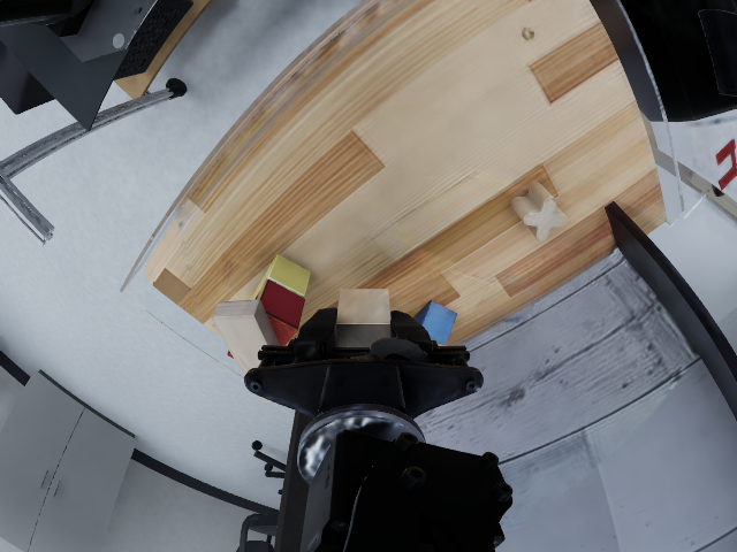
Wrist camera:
For pointing at the yellow block located at (282,267), the required shift in the wrist image is up.
Seen from the wrist camera, the wooden x-shaped block located at (533,211) sits off the gripper axis vertically, at 0.069 meters up.
To point right at the red arch located at (275,299), I need to shift 0.056 meters to the left and 0.010 meters up.
Projected onto the approach axis, the distance from the fingertips to the wooden x-shaped block located at (533,211) comes to 0.011 meters.
The wooden x-shaped block located at (533,211) lies to the gripper's right.
Along where the gripper points, the separation between its tips and the red arch located at (275,299) is 0.016 meters.
